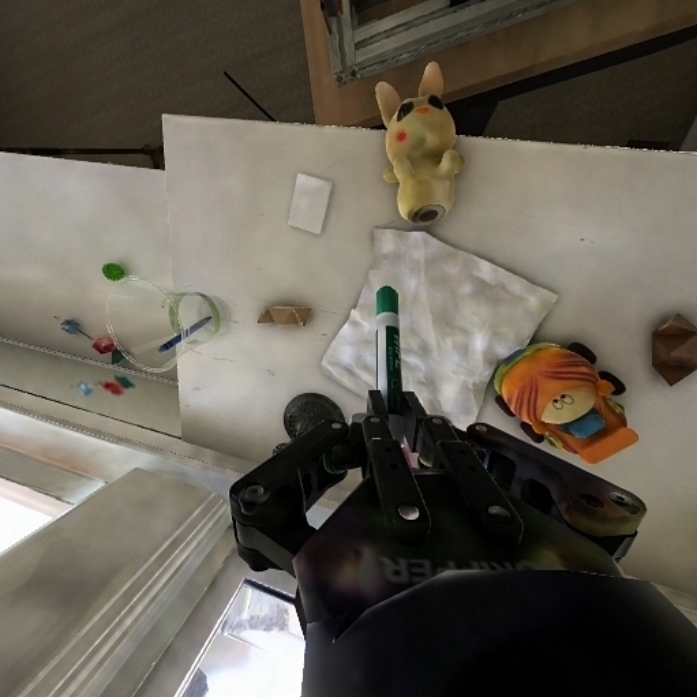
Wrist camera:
Can you tell how far the clear container seen at (131, 322) is from the camera?
Approximately 0.303 m

In this image, which is closer: pixel (409, 521) or the white rectangular tile seen at (313, 212)?
Pixel (409, 521)

Is pixel (90, 206) more remote from the camera than the yellow toy seen at (419, 161)? Write 1 for yes and 0 for no.
1

distance from camera to the orange toy car seen at (589, 428)?
Approximately 0.253 m

Check whether pixel (693, 366) lies at a greater depth than pixel (639, 445). Write 1 for yes and 0 for no.
0

Pixel (512, 135) — depth?
Approximately 1.167 m

How distant is the white rectangular tile seen at (313, 212) from pixel (409, 521)?
Approximately 0.325 m

Determine whether pixel (521, 223) is positioned at a distance of less than 0.6 m from the camera. Write 1 for yes and 0 for no.
1

